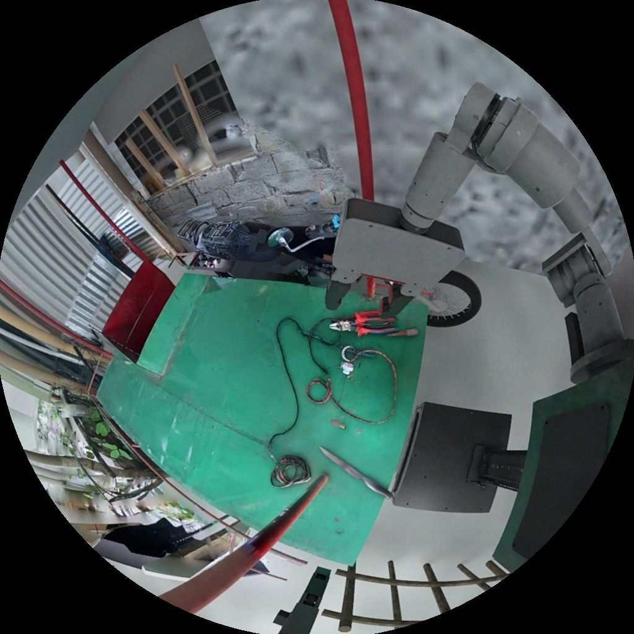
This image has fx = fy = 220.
1. When you look at this photo, can you tell me which of the two, the point at (457, 314) or the reddish pole at (244, 556), is positioned farther away from the camera that took it?
The point at (457, 314)
2. What is the depth value of the point at (359, 269) in inches?
Approximately 13.1 in
3. Find the depth of the silver steel knife at (369, 482). [inches]
Approximately 19.2 in
